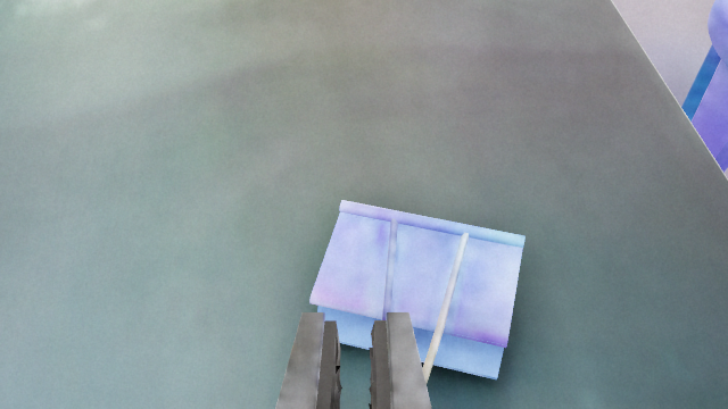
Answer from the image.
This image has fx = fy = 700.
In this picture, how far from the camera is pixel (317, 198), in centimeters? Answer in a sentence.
Pixel (317, 198) sits about 19.6 cm away.
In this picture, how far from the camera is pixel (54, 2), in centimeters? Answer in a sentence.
Pixel (54, 2) sits about 26.1 cm away.
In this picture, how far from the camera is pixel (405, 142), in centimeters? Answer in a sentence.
Pixel (405, 142) sits about 21.2 cm away.
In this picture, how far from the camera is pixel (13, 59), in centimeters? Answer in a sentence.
Pixel (13, 59) sits about 23.8 cm away.
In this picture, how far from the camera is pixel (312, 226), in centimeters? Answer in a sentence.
Pixel (312, 226) sits about 19.0 cm away.
